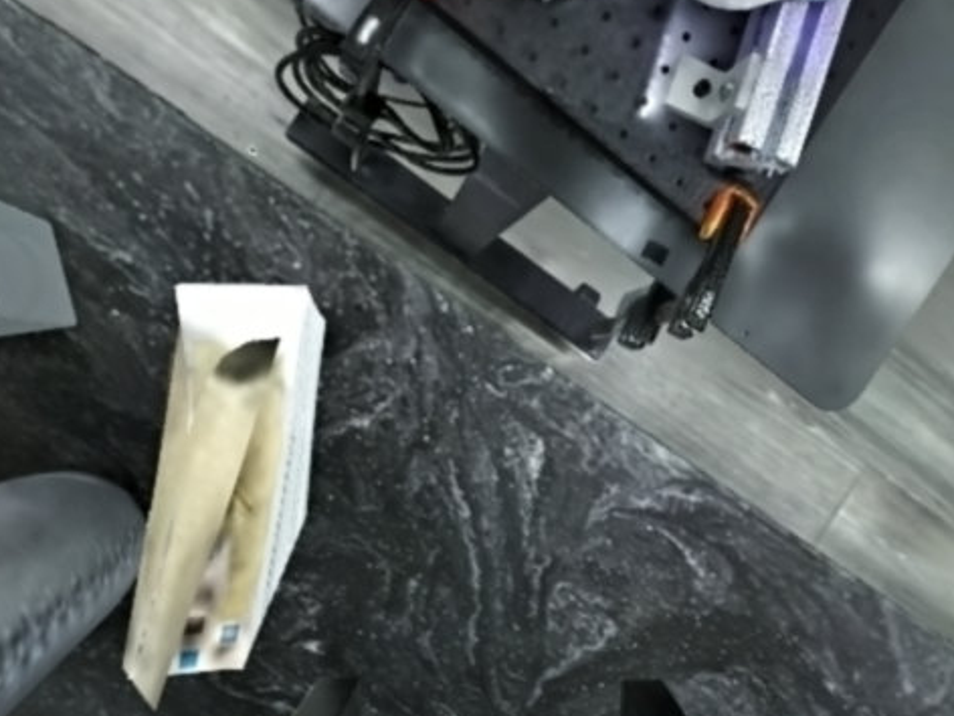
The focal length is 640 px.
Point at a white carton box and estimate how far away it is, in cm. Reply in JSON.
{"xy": [211, 456], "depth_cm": 14.7}
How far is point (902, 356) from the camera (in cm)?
135.6
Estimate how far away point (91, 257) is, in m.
0.285
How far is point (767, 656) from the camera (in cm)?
38.2
